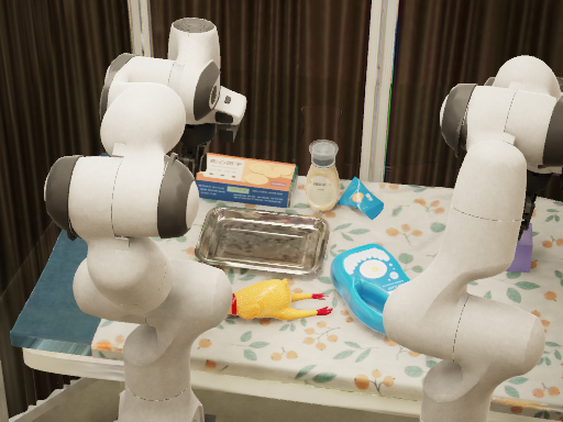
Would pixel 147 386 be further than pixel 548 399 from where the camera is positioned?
No

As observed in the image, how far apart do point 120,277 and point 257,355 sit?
0.706m

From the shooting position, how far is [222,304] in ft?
7.966

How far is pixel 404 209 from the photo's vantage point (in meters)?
3.188

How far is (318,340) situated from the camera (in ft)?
9.438

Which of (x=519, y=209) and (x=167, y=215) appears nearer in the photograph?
(x=167, y=215)

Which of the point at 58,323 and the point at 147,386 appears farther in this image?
the point at 58,323

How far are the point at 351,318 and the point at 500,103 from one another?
70.5 cm

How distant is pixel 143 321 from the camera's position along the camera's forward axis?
2.447m

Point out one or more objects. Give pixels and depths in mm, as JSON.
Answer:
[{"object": "yellow rubber chicken", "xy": [271, 300], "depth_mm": 2892}, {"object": "blue snack packet", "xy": [370, 207], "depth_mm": 3179}, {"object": "steel tray", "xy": [242, 232], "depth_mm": 3123}, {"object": "beige bottle", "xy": [323, 180], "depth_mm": 3131}]

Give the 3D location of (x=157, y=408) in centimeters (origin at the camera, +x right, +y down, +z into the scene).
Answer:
(-20.5, 32.8, 255.6)

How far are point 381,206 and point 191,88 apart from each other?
818mm

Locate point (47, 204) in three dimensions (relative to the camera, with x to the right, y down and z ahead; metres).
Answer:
(-0.328, -0.008, 2.161)

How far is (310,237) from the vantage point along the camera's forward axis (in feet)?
10.207

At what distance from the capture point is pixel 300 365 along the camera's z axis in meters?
2.819

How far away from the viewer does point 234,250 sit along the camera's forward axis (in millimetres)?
3079

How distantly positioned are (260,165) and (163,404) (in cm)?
80.7

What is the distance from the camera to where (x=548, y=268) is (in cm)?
304.1
